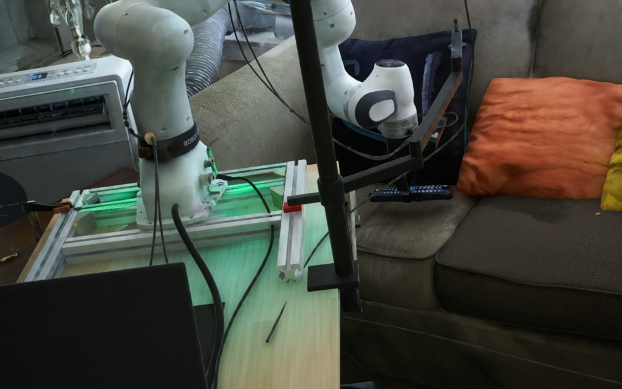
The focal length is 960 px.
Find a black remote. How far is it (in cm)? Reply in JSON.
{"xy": [436, 192], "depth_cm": 230.6}
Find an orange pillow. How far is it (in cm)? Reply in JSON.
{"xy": [512, 157], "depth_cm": 230.8}
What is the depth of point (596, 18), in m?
2.369
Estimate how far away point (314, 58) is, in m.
1.441
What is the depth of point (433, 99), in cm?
243.4
